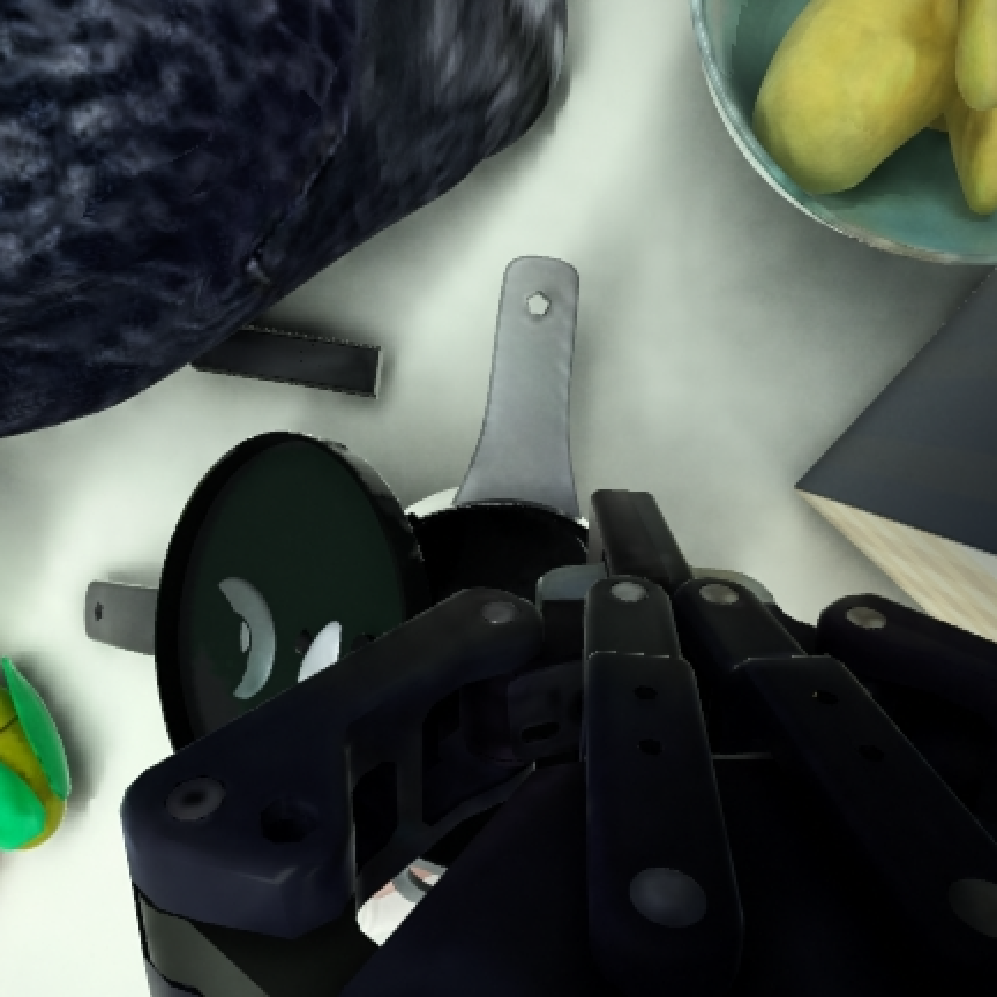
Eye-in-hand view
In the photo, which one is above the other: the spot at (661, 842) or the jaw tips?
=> the jaw tips
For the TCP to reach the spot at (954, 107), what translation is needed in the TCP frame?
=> right 12.3 centimeters / up 7.5 centimeters / forward 15.7 centimeters
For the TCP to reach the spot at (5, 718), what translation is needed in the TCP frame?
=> left 19.9 centimeters / down 13.3 centimeters / forward 11.7 centimeters
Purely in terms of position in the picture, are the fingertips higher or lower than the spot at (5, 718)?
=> higher
